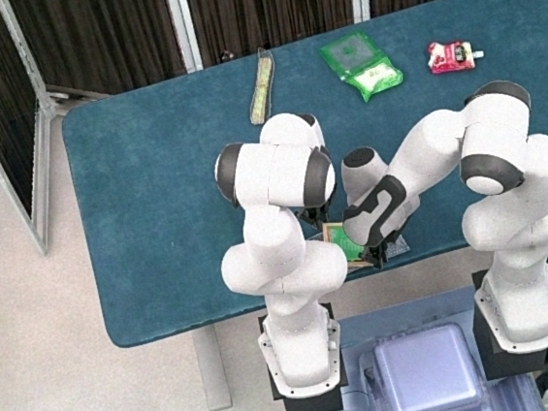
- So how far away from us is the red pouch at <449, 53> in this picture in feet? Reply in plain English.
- The depth of the red pouch at <449, 53> is 10.6 ft.
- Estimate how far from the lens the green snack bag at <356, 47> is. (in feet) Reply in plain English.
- The green snack bag at <356, 47> is at a depth of 10.8 ft.
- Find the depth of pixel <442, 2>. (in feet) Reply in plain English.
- Pixel <442, 2> appears at a camera distance of 11.0 ft.
